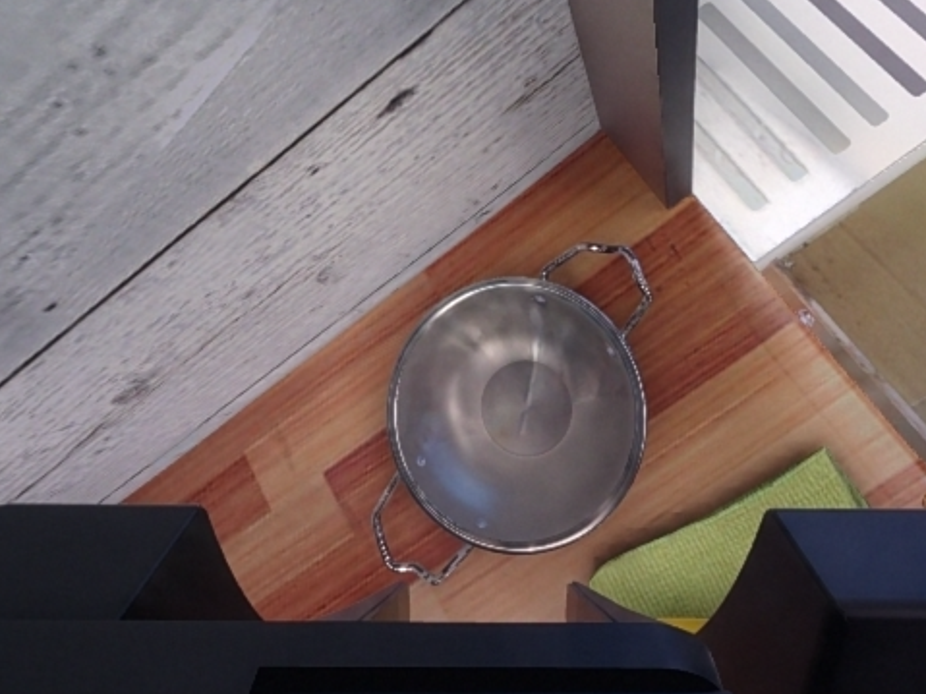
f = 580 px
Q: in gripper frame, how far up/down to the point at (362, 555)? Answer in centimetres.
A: 7.2 centimetres down
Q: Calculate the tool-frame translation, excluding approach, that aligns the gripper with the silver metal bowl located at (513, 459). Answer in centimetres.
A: 0.9 centimetres to the right, 2.7 centimetres down
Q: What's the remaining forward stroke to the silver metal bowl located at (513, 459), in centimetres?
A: 8.4 centimetres
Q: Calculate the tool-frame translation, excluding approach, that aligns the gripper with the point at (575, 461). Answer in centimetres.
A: 3.3 centimetres to the right, 2.2 centimetres down
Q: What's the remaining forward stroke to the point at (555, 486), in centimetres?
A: 7.1 centimetres
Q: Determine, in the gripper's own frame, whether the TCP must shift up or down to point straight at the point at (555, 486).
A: down
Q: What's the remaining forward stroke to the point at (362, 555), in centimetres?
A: 7.8 centimetres
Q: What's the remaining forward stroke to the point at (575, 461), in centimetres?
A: 7.6 centimetres
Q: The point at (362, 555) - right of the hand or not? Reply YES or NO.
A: NO
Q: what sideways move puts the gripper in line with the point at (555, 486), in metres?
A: 0.025 metres to the right
